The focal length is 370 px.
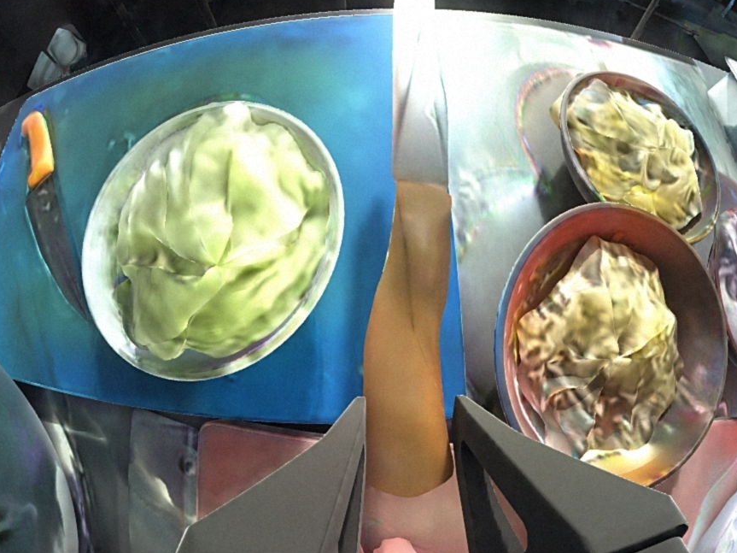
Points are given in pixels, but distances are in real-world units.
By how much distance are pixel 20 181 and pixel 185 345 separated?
0.35 metres

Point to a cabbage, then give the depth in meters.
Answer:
(226, 255), 0.158 meters

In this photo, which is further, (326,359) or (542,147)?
(542,147)

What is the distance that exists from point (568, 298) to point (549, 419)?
0.242ft

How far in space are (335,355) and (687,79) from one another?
550 millimetres

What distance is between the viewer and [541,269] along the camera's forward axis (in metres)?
0.22

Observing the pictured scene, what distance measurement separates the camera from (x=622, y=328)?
0.619 feet

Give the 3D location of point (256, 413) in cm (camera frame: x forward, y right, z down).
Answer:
(21.6, -7.0, 8.6)

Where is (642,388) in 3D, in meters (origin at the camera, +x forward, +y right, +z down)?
(0.191, 0.180, 0.076)

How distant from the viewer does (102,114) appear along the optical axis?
292 mm

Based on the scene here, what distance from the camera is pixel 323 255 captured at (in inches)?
7.47

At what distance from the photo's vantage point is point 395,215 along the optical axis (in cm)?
13.0

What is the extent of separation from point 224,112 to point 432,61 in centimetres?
12.8

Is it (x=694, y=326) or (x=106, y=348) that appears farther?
(x=106, y=348)

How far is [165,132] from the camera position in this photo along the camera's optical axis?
214mm

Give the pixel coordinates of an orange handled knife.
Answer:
[49,229]

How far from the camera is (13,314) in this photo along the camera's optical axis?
0.24 metres

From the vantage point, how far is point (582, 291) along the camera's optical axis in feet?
0.65

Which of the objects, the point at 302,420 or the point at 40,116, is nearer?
the point at 302,420
